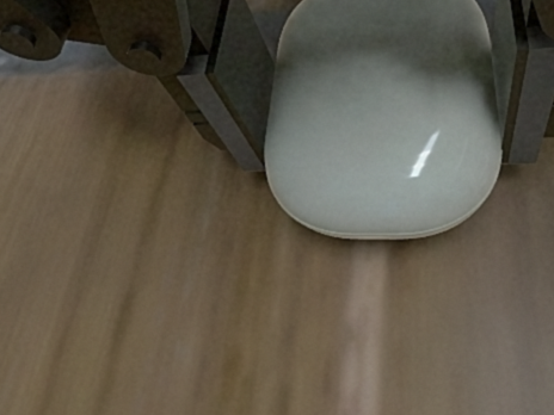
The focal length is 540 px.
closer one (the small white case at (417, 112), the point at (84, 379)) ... small white case at (417, 112)
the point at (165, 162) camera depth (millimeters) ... 140
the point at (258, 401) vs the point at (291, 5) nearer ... point at (258, 401)
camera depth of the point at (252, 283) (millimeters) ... 120
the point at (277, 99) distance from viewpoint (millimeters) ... 105
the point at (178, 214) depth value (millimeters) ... 132
